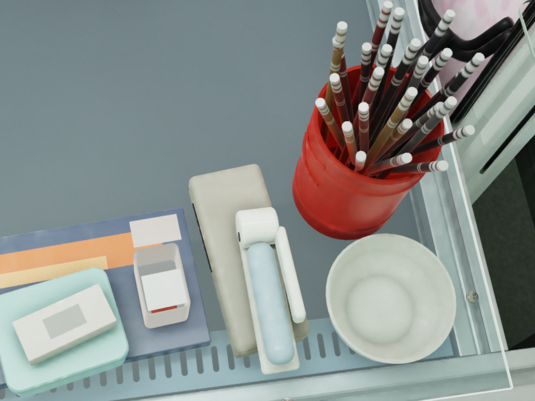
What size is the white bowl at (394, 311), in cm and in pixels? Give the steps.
True span ≈ 9.3 cm
Edge pixels: (383, 233), (398, 363)
Span in pixels = √((398 − 383)² + (363 − 233)²) = 131 px
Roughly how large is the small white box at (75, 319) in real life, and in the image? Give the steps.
True span ≈ 5.8 cm
Edge pixels: (21, 344), (109, 304)
Span in pixels = √((109 − 21)² + (344 − 304)²) = 97 px
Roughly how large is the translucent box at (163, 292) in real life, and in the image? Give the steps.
True span ≈ 5.5 cm
Edge pixels: (154, 245), (169, 324)
Span in pixels = √((169 − 154)² + (324 − 245)²) = 80 px
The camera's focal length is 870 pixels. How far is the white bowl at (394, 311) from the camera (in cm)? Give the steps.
Distance from the camera = focal length × true span ÷ span in pixels = 870 × 9.3 ÷ 131 = 61.8 cm
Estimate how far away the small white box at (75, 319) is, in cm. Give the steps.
Distance from the camera = focal length × true span ÷ span in pixels = 870 × 5.8 ÷ 97 = 52.0 cm
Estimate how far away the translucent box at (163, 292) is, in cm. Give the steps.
Distance from the camera = focal length × true span ÷ span in pixels = 870 × 5.5 ÷ 80 = 59.8 cm
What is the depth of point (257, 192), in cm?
63.6
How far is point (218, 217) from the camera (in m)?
0.623
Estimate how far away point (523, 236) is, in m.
1.554
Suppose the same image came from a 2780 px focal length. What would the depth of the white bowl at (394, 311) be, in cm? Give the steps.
Distance from the camera = focal length × true span ÷ span in pixels = 2780 × 9.3 ÷ 131 = 197.4 cm
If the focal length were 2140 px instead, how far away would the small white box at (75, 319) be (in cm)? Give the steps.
Distance from the camera = focal length × true span ÷ span in pixels = 2140 × 5.8 ÷ 97 = 128.0 cm
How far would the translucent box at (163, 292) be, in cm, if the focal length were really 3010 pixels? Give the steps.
Distance from the camera = focal length × true span ÷ span in pixels = 3010 × 5.5 ÷ 80 = 206.9 cm
